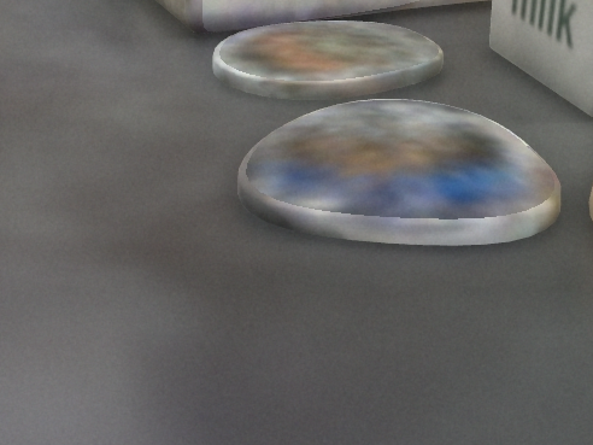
| viewer distance to the small flat oval trinket at (317, 48) (centimetres) | 29 |
| measured depth of the spot at (81, 349) (centimetres) | 17 |
| the spot at (162, 256) observed depth (centimetres) | 20 |
| viewer distance to the spot at (101, 224) (centimetres) | 21 |
